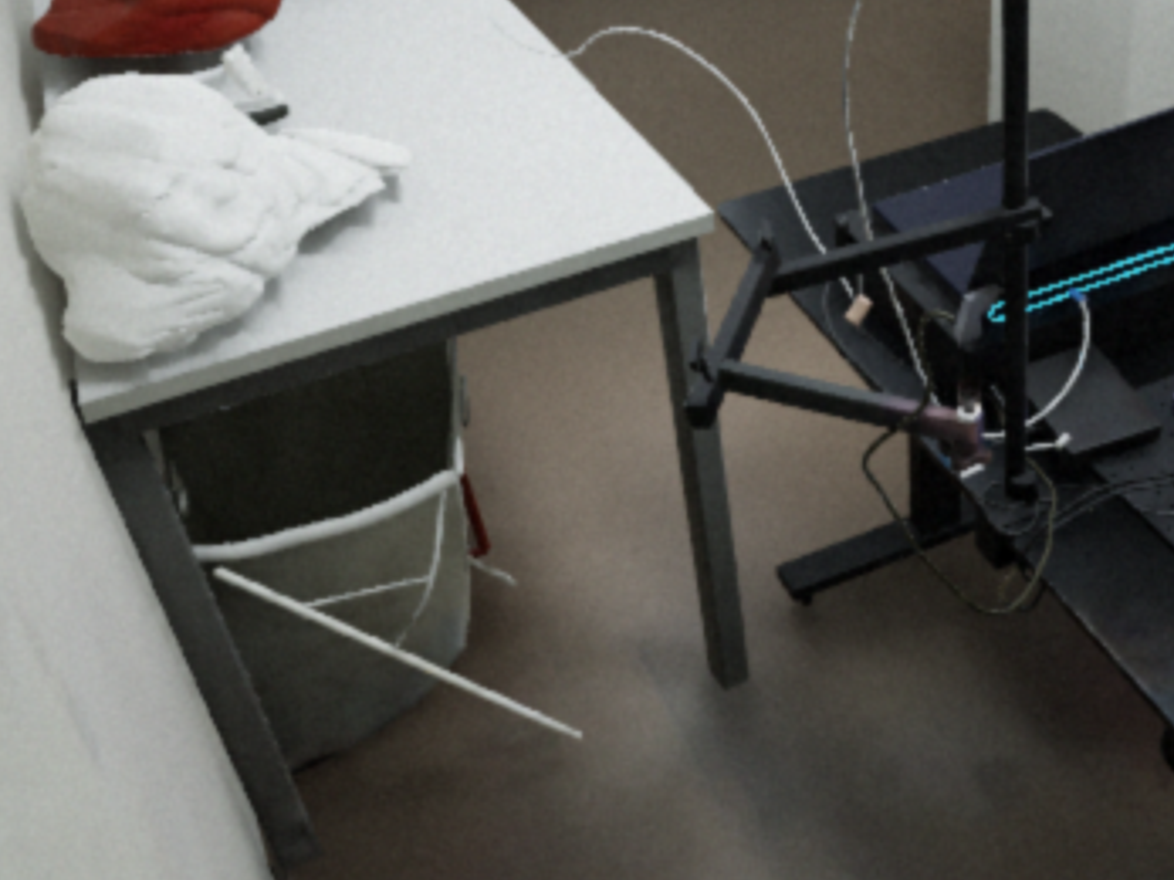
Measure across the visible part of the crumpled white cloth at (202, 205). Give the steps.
Physical size ~ 33.5 cm
Edge pixels: (91, 79), (268, 280)
Size in pixels = sqrt((268 - 91)**2 + (280 - 79)**2) = 268 px
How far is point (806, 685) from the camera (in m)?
2.48
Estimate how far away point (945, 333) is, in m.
1.80
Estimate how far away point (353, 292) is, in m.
1.83
